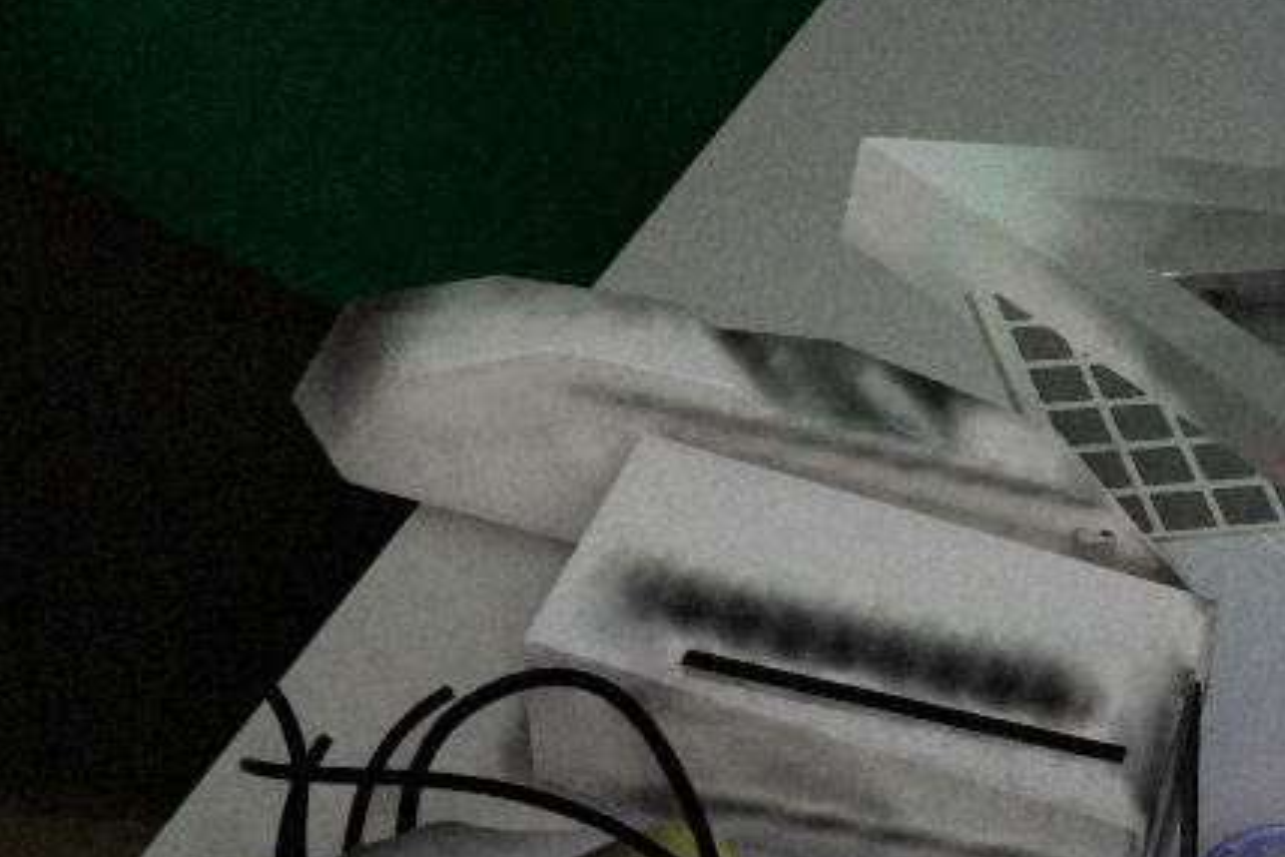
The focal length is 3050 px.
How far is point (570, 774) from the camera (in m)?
0.829
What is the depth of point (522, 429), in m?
0.891
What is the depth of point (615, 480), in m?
0.855
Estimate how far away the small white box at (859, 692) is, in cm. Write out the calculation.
Real size ≈ 18.2 cm
Opposite edges: (548, 599), (1197, 794)
Apparent size = √((1197 - 548)² + (794 - 599)²) = 678 px
Depth = focal length × real size / apparent size = 3050 × 18.2 / 678 = 81.9 cm
